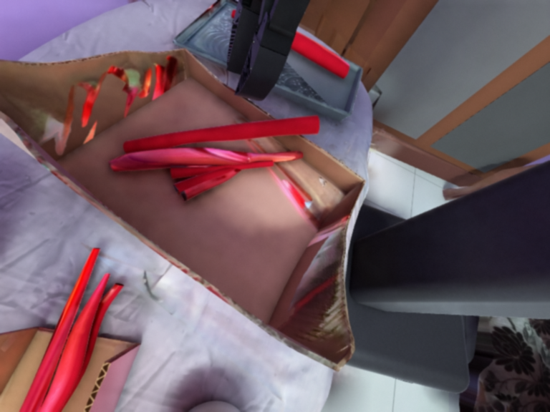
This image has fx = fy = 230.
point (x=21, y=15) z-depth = 12.0in
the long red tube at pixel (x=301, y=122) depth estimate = 12.2in
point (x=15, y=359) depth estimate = 7.4in
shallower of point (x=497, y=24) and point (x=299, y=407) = point (x=299, y=407)
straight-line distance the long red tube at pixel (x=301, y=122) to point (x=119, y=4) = 17.4in
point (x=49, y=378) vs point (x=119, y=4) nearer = point (x=49, y=378)
